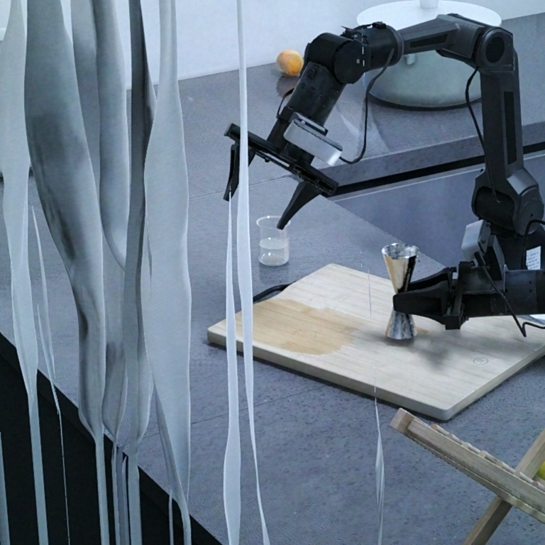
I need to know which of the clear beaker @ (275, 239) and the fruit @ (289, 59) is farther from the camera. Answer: fruit
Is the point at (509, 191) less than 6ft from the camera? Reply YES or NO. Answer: NO
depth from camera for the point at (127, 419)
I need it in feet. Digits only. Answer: 7.3
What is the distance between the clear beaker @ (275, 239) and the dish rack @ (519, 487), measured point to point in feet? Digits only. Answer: 3.7
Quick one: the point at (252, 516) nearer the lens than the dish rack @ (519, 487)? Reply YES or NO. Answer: NO
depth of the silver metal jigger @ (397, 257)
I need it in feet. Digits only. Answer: 7.5
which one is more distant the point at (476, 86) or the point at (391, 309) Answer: point at (476, 86)
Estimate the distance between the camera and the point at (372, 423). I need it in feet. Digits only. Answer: 7.2
